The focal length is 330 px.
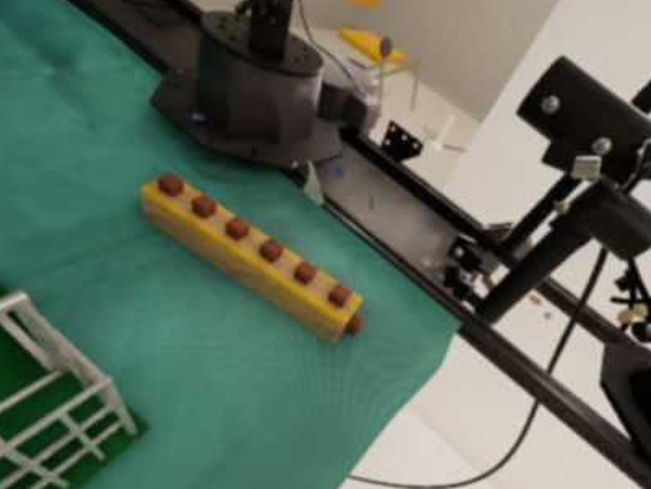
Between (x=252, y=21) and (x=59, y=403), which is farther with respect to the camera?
(x=252, y=21)

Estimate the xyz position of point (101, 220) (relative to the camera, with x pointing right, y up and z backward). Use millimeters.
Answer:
(-171, 13, -293)

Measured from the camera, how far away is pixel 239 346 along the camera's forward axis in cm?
23.9

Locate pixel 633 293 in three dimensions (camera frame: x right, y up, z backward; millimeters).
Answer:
(371, -60, -335)

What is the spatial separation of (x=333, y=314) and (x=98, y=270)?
170 mm

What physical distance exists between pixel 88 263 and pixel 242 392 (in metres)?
0.15

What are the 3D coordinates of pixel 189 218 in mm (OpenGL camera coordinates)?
(-99, 14, -273)

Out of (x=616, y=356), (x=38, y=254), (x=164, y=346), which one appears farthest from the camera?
(x=616, y=356)

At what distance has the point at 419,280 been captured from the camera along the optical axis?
31.1cm

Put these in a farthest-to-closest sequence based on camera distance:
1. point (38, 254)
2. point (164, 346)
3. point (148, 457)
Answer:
point (38, 254), point (164, 346), point (148, 457)

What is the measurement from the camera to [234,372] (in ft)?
0.74

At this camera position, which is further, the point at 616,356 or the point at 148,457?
the point at 616,356

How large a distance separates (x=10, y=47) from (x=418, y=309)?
50.9cm

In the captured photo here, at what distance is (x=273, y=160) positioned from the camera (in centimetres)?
37.0

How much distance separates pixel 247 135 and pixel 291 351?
0.25m

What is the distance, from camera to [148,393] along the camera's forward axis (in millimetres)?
204

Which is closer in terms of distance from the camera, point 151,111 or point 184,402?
point 184,402

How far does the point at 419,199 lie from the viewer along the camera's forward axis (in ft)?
1.50

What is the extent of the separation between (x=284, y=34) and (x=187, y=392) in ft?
1.04

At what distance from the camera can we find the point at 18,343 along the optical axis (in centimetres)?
20.5

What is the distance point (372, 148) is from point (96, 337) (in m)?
0.39

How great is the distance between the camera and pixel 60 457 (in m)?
0.17

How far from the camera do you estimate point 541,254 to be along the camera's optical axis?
0.26m
